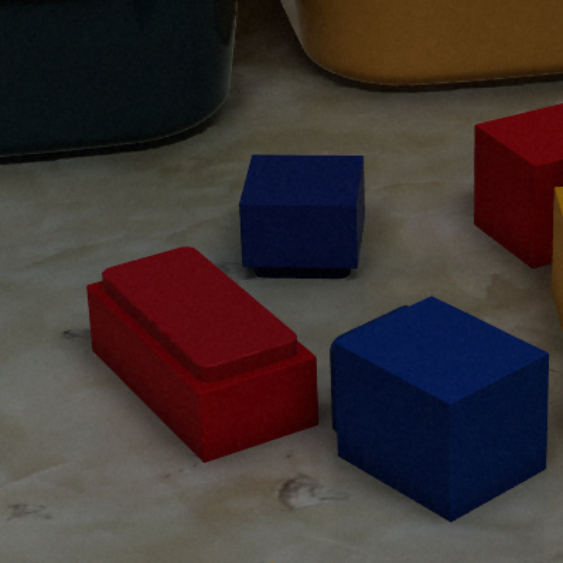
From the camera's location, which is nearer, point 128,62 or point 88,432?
point 88,432

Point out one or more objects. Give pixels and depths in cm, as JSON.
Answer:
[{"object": "small blue toy brick", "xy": [307, 238], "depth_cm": 57.7}]

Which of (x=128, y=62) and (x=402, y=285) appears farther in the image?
(x=128, y=62)

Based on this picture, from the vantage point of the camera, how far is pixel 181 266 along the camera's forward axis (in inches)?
21.38

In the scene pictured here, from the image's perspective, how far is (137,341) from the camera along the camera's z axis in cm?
52.4

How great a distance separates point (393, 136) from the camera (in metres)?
0.667

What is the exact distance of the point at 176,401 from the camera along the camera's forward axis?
51.1cm

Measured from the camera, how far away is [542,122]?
23.44 inches

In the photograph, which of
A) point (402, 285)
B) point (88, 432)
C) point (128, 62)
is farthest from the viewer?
point (128, 62)

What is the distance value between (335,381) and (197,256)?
0.068m

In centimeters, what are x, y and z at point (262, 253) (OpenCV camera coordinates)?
(-0.5, -0.8, 58.0)

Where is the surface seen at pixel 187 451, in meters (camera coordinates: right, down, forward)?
(-0.023, 0.041, 0.511)

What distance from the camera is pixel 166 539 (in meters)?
0.479

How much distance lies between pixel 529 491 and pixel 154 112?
215mm

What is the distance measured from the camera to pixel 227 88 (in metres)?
0.678

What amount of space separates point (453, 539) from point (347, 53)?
0.254m

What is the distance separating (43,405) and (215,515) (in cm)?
6.7

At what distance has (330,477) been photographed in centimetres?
49.9
